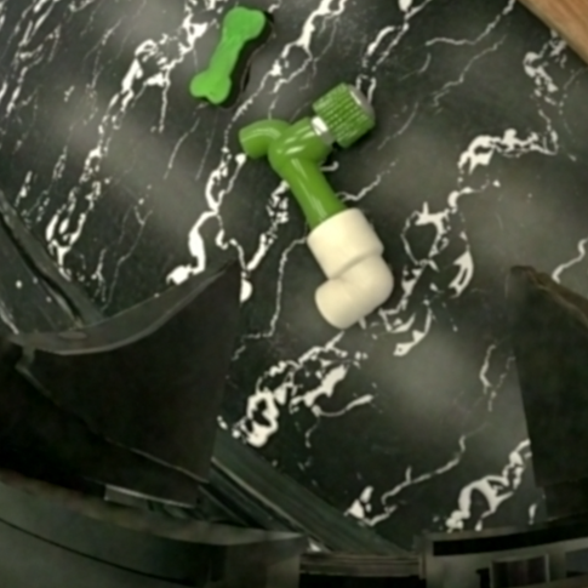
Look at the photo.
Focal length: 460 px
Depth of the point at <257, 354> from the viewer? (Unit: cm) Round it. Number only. 32
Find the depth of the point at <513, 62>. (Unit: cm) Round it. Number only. 24
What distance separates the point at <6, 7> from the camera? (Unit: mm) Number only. 431
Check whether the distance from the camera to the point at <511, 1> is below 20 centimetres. no
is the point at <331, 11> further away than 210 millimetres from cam yes
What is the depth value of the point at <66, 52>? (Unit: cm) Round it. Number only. 38
